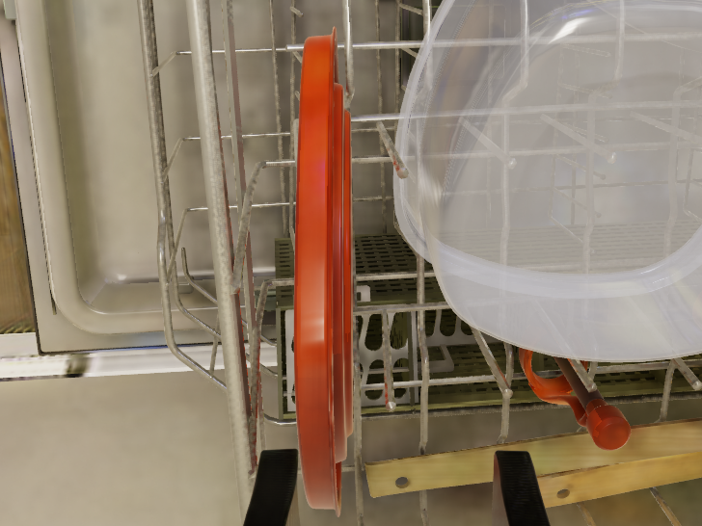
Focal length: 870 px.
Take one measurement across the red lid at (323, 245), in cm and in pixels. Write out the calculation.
Physical size ~ 15.6 cm
Opposite edges: (323, 35), (323, 508)
Size in the image = 508 - 35 = 473 px
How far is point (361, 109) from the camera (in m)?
0.745
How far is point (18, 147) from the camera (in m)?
0.725
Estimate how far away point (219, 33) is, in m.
0.716
